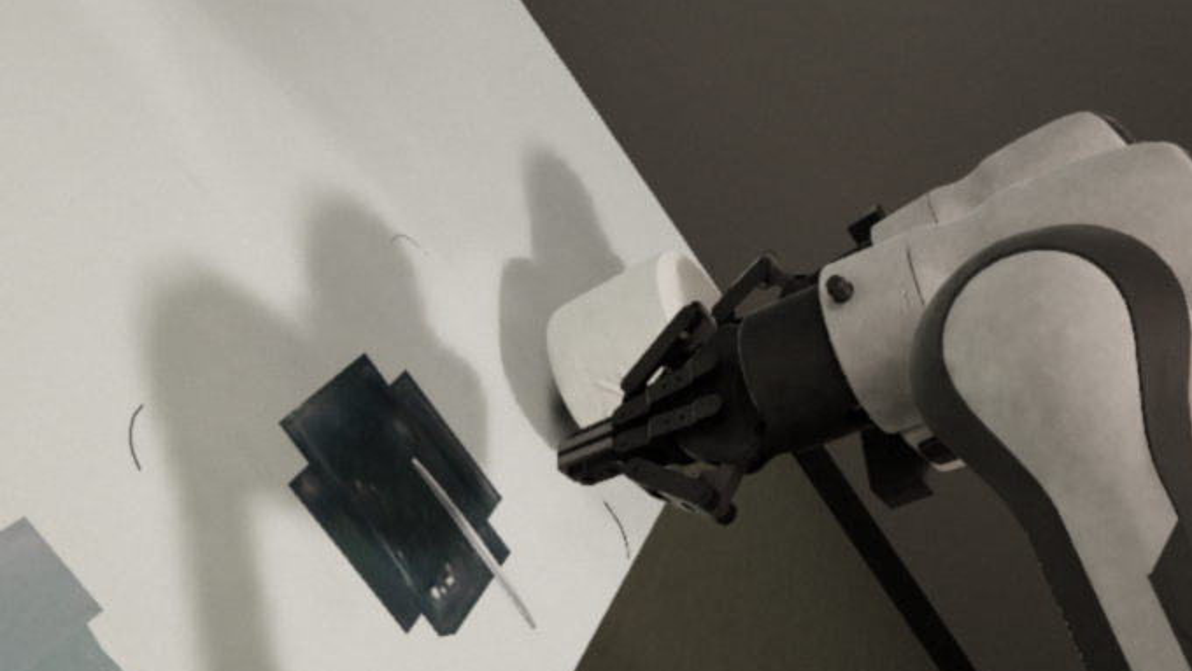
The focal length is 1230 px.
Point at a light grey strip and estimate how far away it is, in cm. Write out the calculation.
Location: (472, 533)
Opposite edges: (414, 457), (534, 622)
Size in pixels = sqrt((534 - 414)^2 + (622 - 457)^2) = 204 px
True size: about 13.0 cm
Distance = focal length * true size / size in pixels = 1230 * 13.0 / 204 = 78.4 cm
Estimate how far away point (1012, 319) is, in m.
0.421
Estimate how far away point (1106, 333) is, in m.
0.408
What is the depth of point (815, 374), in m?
0.572
